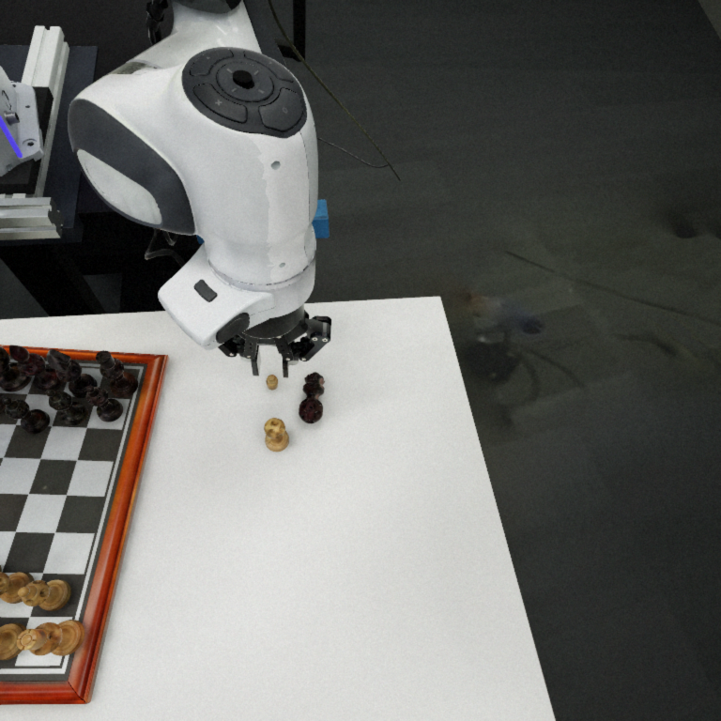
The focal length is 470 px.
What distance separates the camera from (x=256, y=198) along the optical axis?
0.288m

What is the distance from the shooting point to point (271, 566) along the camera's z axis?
0.521 m

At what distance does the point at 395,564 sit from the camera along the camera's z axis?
537 mm

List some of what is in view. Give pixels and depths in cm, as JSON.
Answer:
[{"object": "black pawn", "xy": [95, 394], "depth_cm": 51.3}, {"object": "black bishop", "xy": [40, 380], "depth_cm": 55.6}, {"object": "light wooden pawn", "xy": [51, 597], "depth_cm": 44.9}]

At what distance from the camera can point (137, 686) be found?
456 millimetres

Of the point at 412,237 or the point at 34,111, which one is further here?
the point at 412,237

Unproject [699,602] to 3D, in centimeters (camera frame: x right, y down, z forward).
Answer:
(91.9, 65.5, 127.0)

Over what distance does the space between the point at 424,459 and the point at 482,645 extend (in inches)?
8.27

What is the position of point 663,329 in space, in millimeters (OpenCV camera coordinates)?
(1109, -112, 1717)

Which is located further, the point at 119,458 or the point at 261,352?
the point at 261,352

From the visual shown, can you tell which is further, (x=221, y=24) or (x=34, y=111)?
(x=34, y=111)

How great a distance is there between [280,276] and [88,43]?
2.692 feet

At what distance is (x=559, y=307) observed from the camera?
171.0 centimetres

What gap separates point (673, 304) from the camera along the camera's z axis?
1.784 m

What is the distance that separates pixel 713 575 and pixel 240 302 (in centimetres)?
157.3

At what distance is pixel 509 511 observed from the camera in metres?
1.327

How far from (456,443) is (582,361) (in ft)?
3.868

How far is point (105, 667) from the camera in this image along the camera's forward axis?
460 mm
